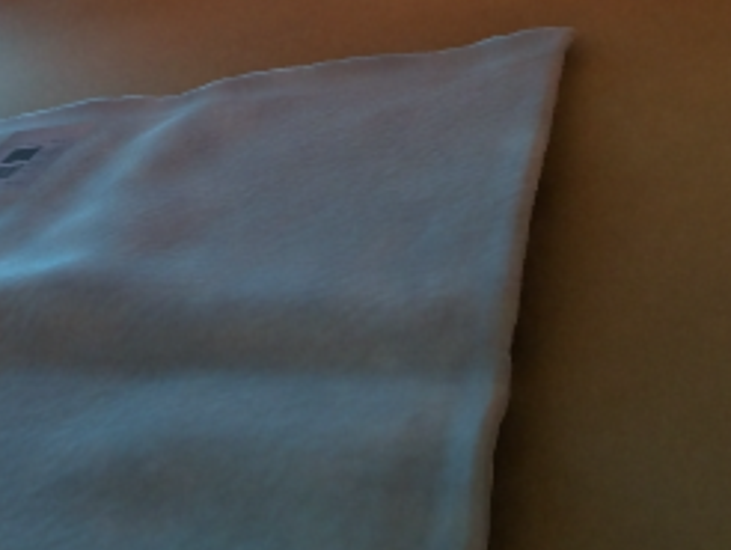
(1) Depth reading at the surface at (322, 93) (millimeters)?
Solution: 272
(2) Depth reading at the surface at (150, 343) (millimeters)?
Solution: 170
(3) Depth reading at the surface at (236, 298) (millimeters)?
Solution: 170
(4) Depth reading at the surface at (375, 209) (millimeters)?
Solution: 195
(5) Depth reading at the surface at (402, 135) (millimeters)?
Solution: 227
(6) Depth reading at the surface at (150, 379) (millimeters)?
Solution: 165
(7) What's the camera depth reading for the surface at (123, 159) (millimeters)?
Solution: 265
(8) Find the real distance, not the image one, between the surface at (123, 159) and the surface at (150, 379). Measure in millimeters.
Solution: 120
